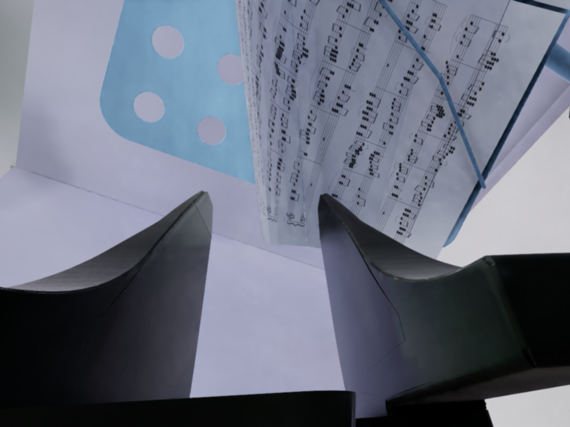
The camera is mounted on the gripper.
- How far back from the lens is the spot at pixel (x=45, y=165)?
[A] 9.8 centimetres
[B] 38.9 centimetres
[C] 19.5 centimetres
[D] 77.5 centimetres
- D
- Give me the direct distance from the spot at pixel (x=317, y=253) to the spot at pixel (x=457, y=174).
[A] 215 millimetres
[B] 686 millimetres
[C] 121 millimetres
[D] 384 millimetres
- B
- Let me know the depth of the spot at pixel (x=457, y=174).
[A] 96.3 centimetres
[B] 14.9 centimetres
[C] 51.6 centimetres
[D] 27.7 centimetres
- D
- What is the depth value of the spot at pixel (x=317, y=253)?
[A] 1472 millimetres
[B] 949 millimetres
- B
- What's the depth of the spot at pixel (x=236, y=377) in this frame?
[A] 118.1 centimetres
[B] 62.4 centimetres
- B
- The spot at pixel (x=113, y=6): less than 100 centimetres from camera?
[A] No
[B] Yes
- B
